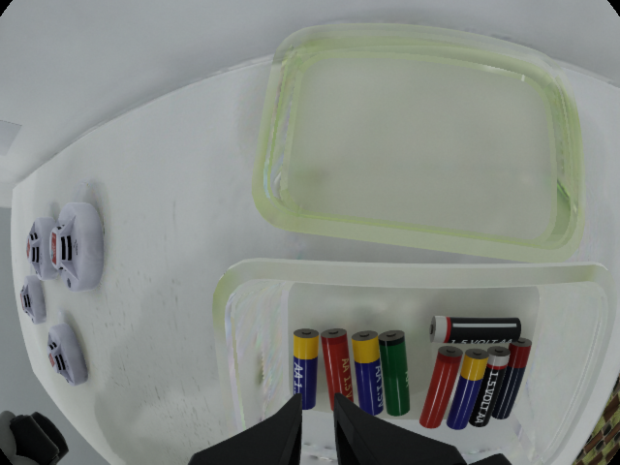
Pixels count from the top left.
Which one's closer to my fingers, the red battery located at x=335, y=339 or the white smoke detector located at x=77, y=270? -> red battery
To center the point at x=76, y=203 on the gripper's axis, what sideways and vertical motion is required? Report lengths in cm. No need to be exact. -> 24 to the left; 11 up
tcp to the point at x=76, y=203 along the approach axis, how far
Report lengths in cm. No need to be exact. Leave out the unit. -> 8
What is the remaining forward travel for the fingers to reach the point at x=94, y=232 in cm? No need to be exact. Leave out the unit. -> 9
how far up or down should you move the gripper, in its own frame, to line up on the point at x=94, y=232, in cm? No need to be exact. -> 8 up
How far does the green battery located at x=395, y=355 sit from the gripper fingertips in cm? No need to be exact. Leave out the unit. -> 4
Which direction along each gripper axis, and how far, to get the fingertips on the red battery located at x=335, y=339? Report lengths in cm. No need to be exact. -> 1 to the right; 3 up; 1 forward
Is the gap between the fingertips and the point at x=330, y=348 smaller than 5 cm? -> yes
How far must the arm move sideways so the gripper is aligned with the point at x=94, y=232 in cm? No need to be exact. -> 21 to the left
